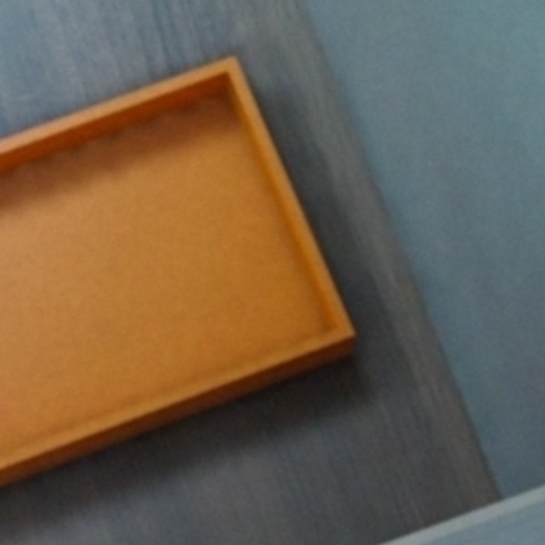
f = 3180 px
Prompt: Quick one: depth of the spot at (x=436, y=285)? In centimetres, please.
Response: approx. 203 cm

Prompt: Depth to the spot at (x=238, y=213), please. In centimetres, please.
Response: approx. 210 cm

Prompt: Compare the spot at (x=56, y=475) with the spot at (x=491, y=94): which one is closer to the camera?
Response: the spot at (x=491, y=94)

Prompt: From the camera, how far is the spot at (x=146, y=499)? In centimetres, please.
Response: approx. 204 cm

